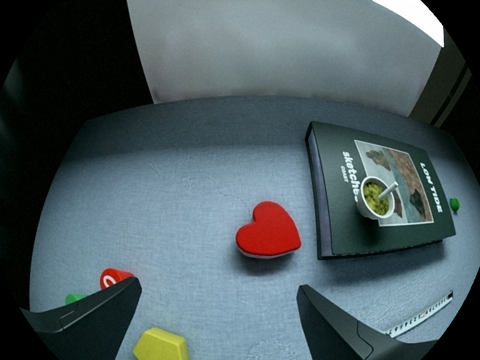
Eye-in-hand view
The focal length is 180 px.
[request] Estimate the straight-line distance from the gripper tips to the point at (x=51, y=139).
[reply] Distance is 42.2 cm.
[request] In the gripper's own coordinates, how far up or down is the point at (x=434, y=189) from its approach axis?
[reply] Go 2.9 cm up.
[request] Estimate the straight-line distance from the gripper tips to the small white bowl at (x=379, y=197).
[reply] Distance is 14.9 cm.
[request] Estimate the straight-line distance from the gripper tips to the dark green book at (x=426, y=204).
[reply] Distance is 26.4 cm.
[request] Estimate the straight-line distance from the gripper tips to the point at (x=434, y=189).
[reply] Distance is 31.5 cm.
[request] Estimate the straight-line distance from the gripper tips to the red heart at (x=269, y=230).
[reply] Distance is 8.1 cm.
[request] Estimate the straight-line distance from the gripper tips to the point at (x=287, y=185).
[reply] Distance is 14.4 cm.
